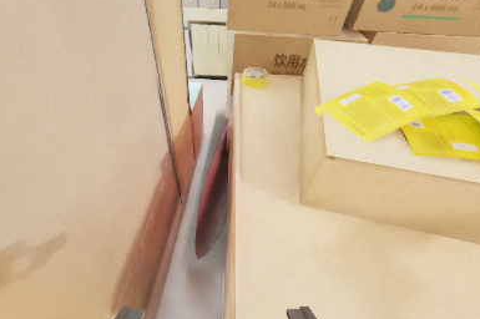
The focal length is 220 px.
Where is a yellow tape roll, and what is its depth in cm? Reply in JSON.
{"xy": [254, 77], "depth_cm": 95.2}
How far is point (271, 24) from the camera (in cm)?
97.3
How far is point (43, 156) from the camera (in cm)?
32.2
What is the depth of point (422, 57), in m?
0.784
